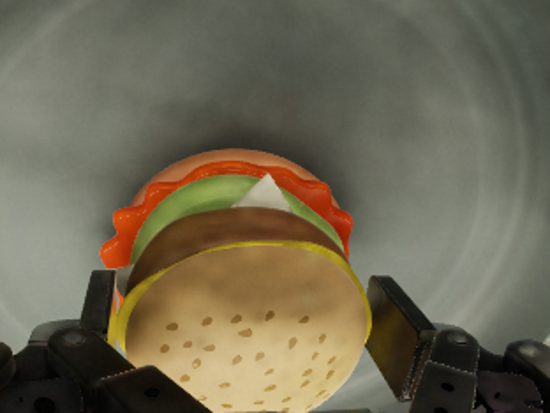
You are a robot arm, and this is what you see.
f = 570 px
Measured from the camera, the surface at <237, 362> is 5.2 inches away.
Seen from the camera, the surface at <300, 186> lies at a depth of 6.5 inches.
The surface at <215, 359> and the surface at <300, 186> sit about 2.3 inches from each other.
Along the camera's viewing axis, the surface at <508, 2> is 5.7 inches out.
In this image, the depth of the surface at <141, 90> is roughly 6.1 inches.
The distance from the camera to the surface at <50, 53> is 5.7 inches.
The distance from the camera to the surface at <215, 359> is 5.2 inches.
